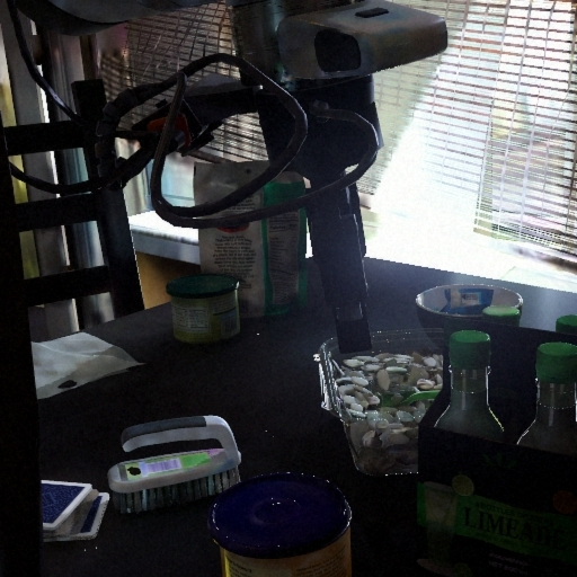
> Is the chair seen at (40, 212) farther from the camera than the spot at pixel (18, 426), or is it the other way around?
the chair seen at (40, 212)
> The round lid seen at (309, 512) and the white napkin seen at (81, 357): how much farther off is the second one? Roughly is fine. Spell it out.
forty-five centimetres
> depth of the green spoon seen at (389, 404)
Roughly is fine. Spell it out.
seventy-eight centimetres
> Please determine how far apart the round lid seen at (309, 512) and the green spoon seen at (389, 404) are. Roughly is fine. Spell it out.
twenty-five centimetres
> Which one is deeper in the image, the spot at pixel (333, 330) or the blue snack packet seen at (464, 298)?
the spot at pixel (333, 330)
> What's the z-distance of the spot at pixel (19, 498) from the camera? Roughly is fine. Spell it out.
nine centimetres
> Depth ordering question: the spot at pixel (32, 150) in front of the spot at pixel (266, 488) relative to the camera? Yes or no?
no
